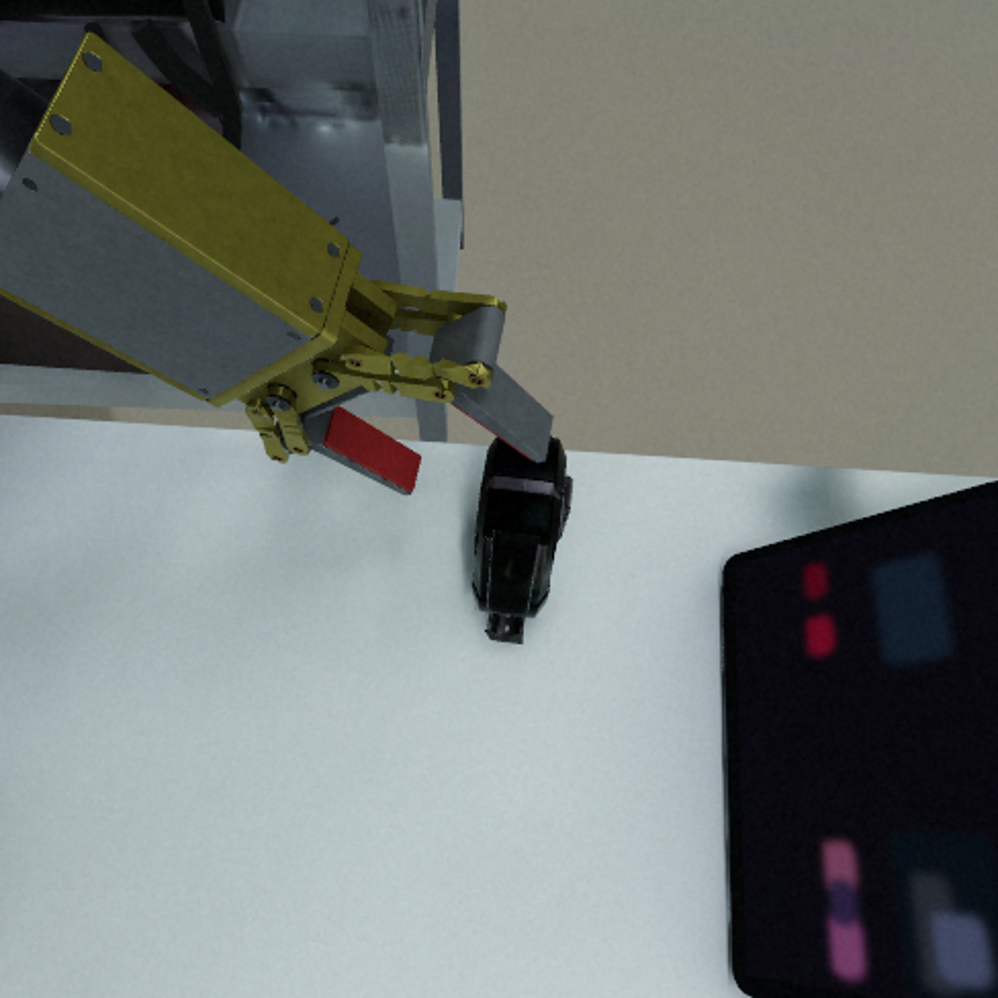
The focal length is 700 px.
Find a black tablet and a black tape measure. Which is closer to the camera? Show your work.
Black tablet: pixel (941, 759), depth ≈ 29.7 cm
Black tape measure: pixel (510, 489), depth ≈ 34.8 cm
Comparison: 29.7 < 34.8
Closer to the camera: black tablet
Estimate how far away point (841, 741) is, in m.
0.33
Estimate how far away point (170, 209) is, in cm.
19.9
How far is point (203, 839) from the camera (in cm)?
35.3
